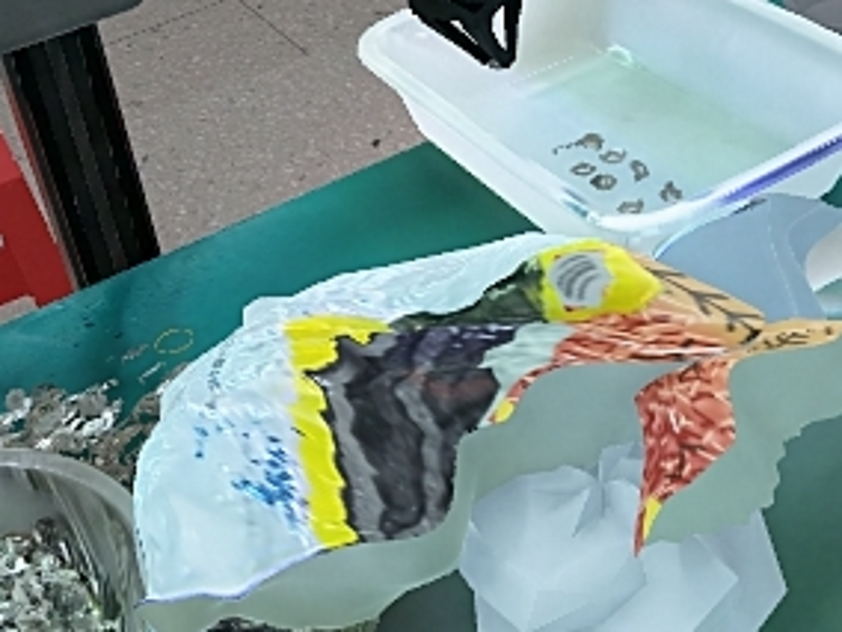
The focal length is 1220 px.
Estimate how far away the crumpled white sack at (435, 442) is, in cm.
64.7
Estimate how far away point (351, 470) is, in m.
0.66
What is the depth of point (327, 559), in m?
0.60
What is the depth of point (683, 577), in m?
0.62
